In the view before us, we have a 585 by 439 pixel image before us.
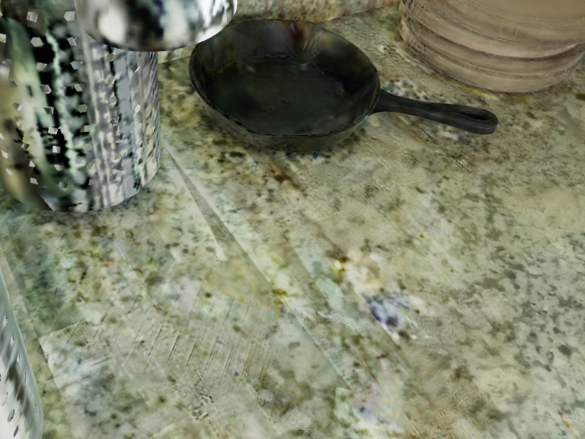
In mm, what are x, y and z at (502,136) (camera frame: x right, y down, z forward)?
(183, -72, 576)

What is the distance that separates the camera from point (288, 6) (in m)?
0.63

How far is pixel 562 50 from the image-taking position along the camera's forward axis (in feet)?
1.98

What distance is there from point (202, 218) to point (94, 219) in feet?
0.24

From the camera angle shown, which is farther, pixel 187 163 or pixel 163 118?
pixel 163 118

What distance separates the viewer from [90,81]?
0.38 m

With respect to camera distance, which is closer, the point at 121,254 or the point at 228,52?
the point at 121,254

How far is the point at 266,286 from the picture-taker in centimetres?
43.4

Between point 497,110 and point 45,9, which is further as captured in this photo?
point 497,110

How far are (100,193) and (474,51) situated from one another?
13.96 inches

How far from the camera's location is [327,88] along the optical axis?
58.7 cm

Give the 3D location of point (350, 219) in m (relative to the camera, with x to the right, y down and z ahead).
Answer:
(0.043, 0.000, 0.484)

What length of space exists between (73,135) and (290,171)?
0.560 feet

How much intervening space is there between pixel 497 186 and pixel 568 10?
19.3 cm

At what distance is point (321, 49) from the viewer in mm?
604

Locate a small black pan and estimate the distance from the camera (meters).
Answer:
(257, 85), 0.576 meters

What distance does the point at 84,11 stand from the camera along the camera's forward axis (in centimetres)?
25.0

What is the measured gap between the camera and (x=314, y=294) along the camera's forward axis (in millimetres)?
433
